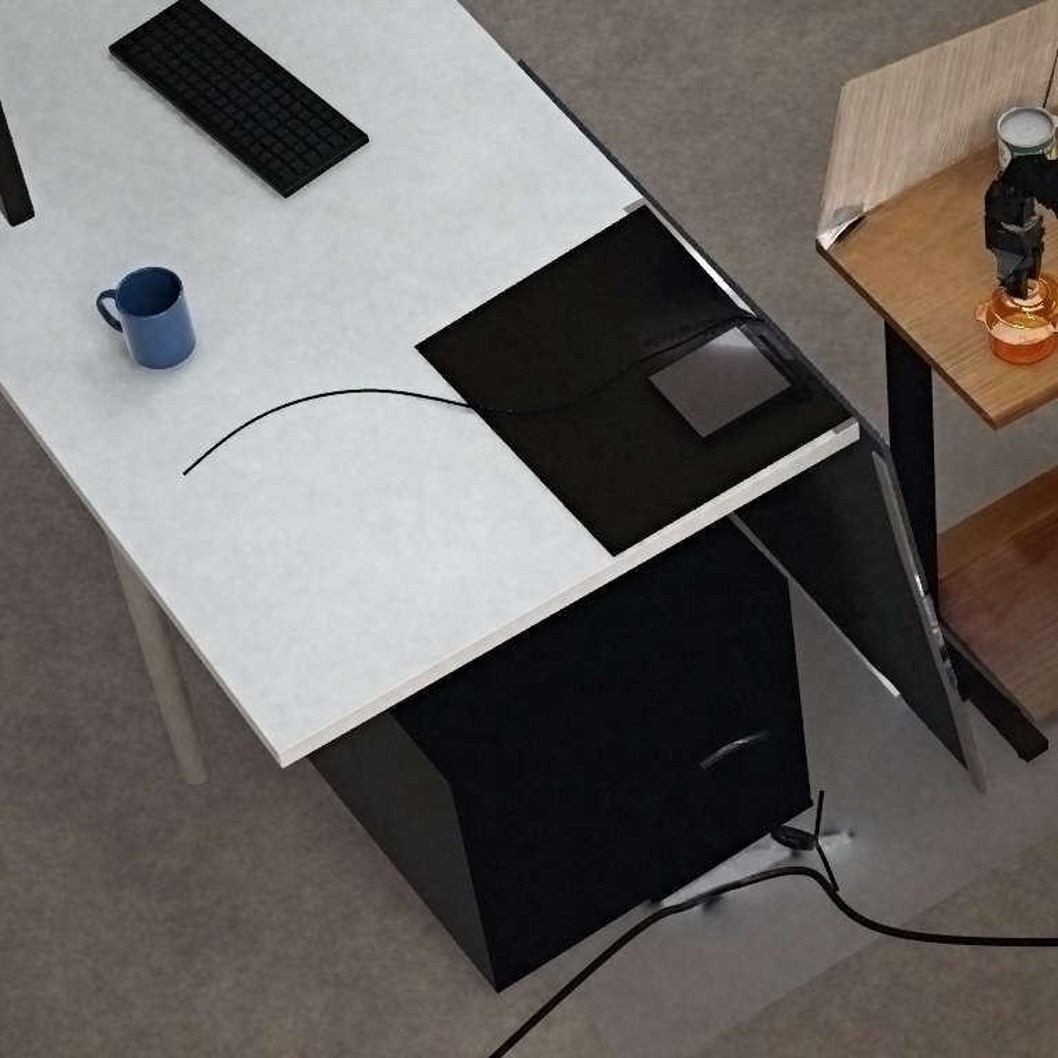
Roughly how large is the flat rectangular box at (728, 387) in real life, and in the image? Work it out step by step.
Real span ≈ 14.0 cm
Edge pixels: (679, 415), (783, 357)
Apparent span = √((783 - 679)² + (415 - 357)²) = 119 px
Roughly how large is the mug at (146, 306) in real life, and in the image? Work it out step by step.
Real span ≈ 11.8 cm
Edge pixels: (126, 275), (183, 361)
Apparent span = √((183 - 126)² + (361 - 275)²) = 103 px
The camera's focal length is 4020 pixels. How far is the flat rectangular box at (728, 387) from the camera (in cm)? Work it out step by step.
Depth = focal length · real span / apparent span = 4020 · 14.0 / 119 = 472.9 cm
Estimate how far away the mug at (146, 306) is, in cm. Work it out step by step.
Depth = focal length · real span / apparent span = 4020 · 11.8 / 103 = 460.5 cm
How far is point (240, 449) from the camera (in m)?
4.546
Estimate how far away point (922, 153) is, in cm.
463.2
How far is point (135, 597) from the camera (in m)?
4.856
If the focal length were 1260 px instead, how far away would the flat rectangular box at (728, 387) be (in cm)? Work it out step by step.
Depth = focal length · real span / apparent span = 1260 · 14.0 / 119 = 148.2 cm
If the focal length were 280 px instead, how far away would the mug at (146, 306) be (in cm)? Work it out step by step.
Depth = focal length · real span / apparent span = 280 · 11.8 / 103 = 32.1 cm
